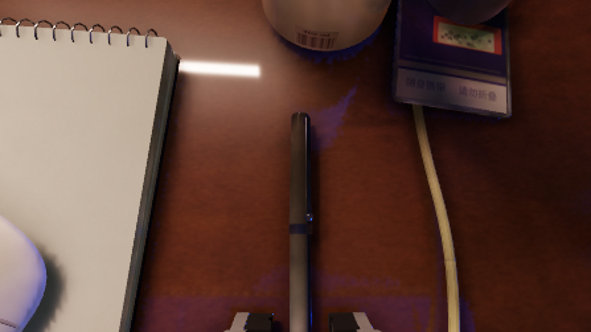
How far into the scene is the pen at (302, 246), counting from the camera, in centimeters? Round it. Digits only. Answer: 13
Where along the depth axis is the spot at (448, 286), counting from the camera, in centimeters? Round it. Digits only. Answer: 13
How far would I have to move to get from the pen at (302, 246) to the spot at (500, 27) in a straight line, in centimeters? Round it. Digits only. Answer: 15
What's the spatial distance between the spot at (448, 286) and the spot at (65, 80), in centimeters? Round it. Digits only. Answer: 19
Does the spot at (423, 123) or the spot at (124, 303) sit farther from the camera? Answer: spot at (423, 123)
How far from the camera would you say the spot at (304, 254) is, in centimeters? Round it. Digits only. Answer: 13
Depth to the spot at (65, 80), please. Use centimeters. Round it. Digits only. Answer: 14
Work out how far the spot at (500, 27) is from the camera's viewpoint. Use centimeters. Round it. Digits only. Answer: 16
